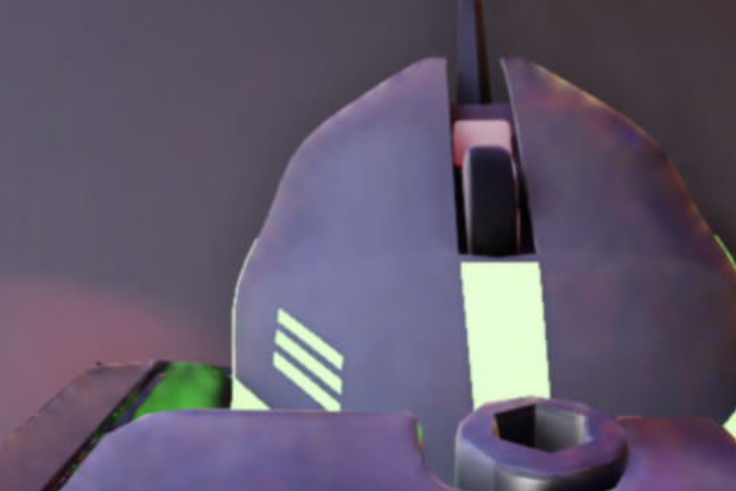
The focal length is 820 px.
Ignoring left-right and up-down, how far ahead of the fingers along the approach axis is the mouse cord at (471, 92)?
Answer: 27 millimetres forward.
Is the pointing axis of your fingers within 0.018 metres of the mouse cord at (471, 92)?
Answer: no
